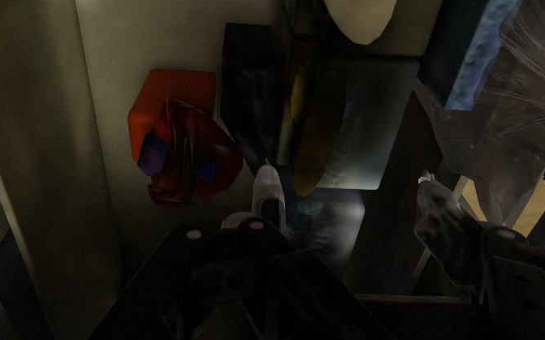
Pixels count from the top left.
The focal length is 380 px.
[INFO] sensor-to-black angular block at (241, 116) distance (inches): 12
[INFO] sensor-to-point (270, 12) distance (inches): 14
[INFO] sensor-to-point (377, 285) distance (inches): 17
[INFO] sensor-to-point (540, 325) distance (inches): 3
